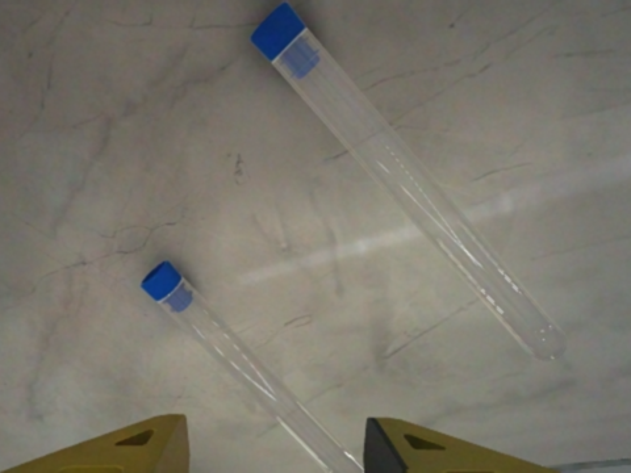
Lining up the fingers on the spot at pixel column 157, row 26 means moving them 4.1 cm to the left and 7.9 cm up.
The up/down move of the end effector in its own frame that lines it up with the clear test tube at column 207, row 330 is 4.0 cm down.
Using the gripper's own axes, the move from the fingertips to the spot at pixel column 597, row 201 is 11.0 cm to the right, 2.4 cm up and 8.2 cm forward.
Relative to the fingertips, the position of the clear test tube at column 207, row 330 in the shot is higher.
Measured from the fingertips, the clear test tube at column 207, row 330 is 10.9 cm away.
